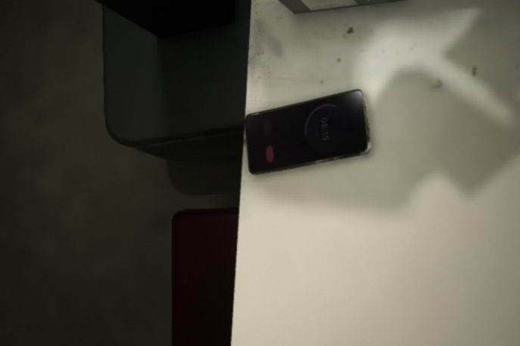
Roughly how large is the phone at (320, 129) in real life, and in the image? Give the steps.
True size ≈ 16.8 cm
Opposite edges: (246, 144), (369, 120)
Size in the image = √((369 - 246)² + (144 - 120)²) = 125 px
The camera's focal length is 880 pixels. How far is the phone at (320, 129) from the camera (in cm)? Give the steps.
Depth = focal length × true size / size in the image = 880 × 16.8 / 125 = 118.3 cm
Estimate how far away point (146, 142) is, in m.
1.790
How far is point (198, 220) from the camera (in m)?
1.561
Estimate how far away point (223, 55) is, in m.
1.735
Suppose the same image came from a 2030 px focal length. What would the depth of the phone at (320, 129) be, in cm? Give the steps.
Depth = focal length × true size / size in the image = 2030 × 16.8 / 125 = 272.8 cm
